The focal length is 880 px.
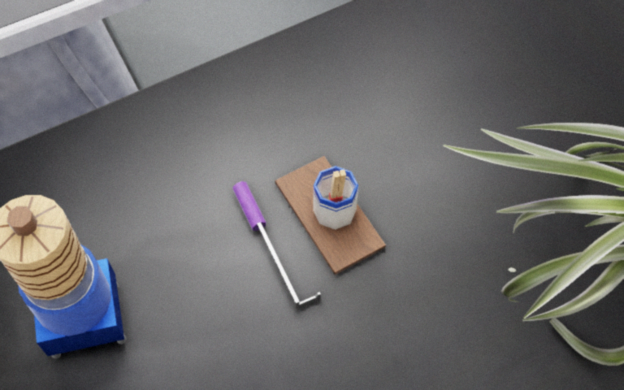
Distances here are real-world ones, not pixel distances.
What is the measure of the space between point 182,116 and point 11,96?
1.426 ft

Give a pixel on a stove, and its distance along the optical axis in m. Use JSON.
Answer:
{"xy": [75, 333], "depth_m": 0.962}

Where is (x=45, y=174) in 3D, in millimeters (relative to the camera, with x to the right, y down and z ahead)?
(-346, -27, 1138)

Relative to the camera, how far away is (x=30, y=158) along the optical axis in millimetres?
1149

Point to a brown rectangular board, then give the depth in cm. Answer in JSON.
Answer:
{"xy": [295, 191], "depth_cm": 111.6}

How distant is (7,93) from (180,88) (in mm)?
409

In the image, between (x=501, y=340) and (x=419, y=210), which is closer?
(x=501, y=340)

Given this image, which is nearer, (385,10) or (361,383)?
(361,383)

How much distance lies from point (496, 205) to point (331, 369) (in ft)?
0.989

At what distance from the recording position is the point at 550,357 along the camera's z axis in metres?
1.020

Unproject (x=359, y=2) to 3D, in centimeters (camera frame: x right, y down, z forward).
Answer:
(6.9, -28.1, 127.8)

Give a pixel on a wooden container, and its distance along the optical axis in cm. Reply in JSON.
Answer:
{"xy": [51, 272], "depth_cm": 83.7}

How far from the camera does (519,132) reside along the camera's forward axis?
117.0 centimetres

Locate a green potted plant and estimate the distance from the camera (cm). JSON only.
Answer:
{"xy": [569, 271], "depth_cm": 79.7}

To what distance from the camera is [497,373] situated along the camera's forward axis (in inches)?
39.80

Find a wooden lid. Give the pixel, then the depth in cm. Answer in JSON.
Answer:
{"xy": [29, 218], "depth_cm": 79.9}

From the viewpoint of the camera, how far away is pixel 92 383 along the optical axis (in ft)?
3.297

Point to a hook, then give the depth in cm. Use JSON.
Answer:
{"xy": [256, 214], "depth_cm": 108.9}

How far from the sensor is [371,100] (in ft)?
3.918

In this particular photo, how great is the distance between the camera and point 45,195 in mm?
1123

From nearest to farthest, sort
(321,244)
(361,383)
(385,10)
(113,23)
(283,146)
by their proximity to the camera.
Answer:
(361,383) → (321,244) → (283,146) → (385,10) → (113,23)

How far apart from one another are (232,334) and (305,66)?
401 millimetres

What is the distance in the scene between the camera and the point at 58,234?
81.8 centimetres
